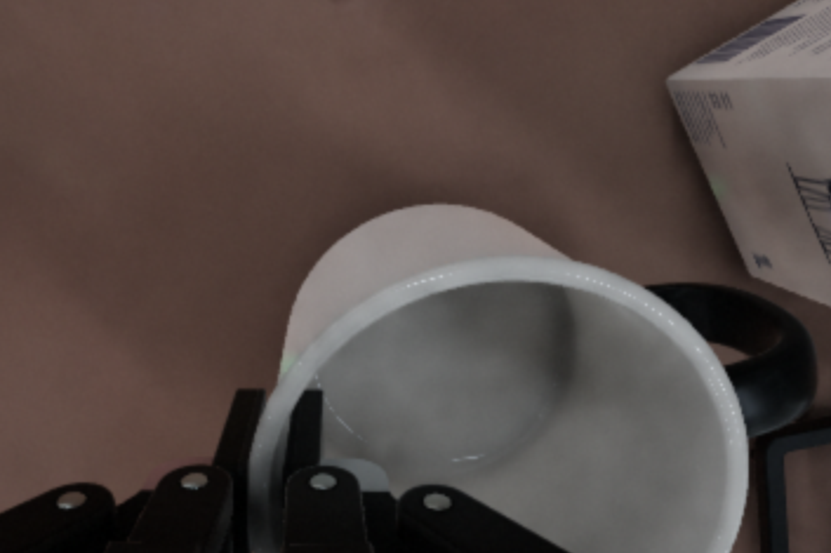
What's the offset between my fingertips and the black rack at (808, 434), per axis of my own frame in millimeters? right by 172; down by 37; forward by 70
